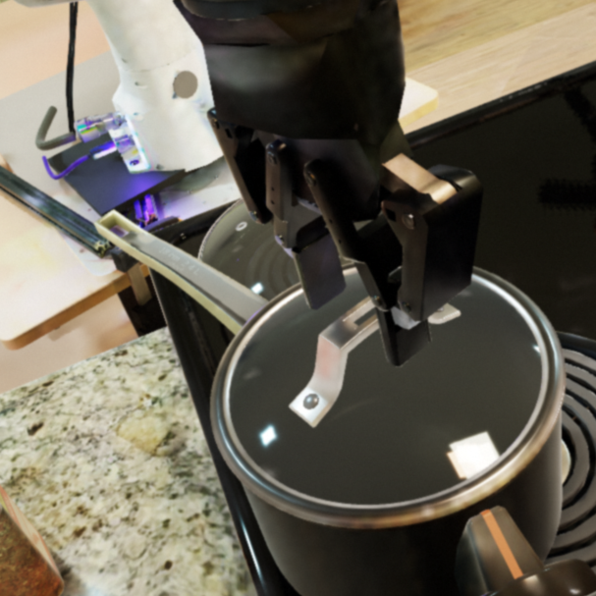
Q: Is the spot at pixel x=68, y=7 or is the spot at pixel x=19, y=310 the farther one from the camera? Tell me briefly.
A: Probably the spot at pixel x=68, y=7.
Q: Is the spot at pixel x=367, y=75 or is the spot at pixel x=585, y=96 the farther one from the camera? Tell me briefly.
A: Probably the spot at pixel x=585, y=96.
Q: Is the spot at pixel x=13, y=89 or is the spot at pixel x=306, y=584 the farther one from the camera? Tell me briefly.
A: Probably the spot at pixel x=13, y=89.
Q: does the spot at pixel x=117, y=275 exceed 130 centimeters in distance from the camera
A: No.
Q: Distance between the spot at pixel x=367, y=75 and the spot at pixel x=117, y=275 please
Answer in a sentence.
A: I get 74.8 centimeters.
